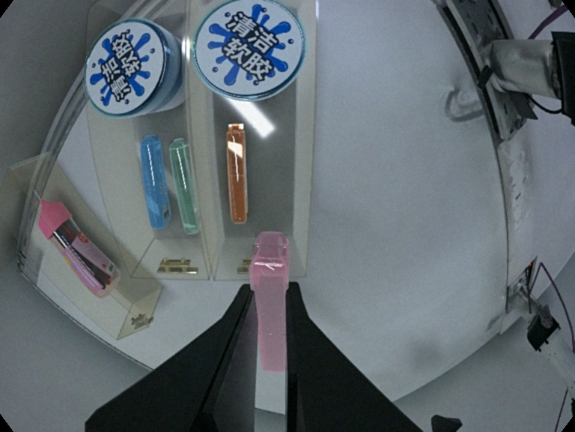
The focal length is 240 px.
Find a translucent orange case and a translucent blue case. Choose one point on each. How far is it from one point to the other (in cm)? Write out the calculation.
Translucent orange case: pixel (236, 143), depth ≈ 18.2 cm
Translucent blue case: pixel (156, 206), depth ≈ 19.2 cm
Gap across the image ≈ 9.0 cm
Depth gap = 19.2 - 18.2 = 1.0 cm
Distance = sqrt(gap across the image^2 + depth gap^2) = sqrt(9.0^2 + 1.0^2) = 9.1 cm
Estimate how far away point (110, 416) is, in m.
0.024
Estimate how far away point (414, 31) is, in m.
0.166
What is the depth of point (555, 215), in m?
0.319
